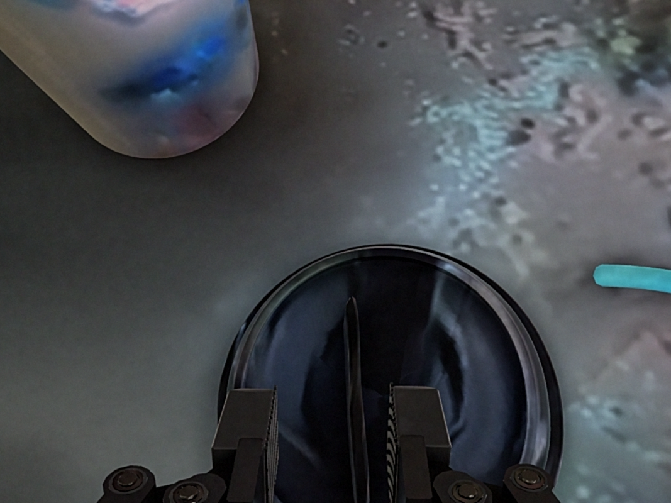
Work out how far the spot at pixel (397, 304) is from the camera's viewpoint. [cm]
Answer: 18.4
Need depth of the spot at pixel (312, 454) from the camera. [cm]
Answer: 17.4
What's the camera depth reading for the spot at pixel (228, 451)? [cm]
Answer: 11.9
Could you estimate how far the spot at pixel (312, 467) is from the camera? [cm]
Answer: 17.3
How far away from the viewer does the spot at pixel (135, 51) sit? [cm]
Answer: 16.9
Based on this photo, what's the distance between the spot at pixel (166, 97) and the spot at pixel (135, 51)? [cm]
Answer: 2.4
What's the camera's distance to the spot at pixel (166, 97)? [cm]
Answer: 19.1
Find out if the spot at pixel (305, 314) is farther than 50 centimeters from the camera
Answer: No
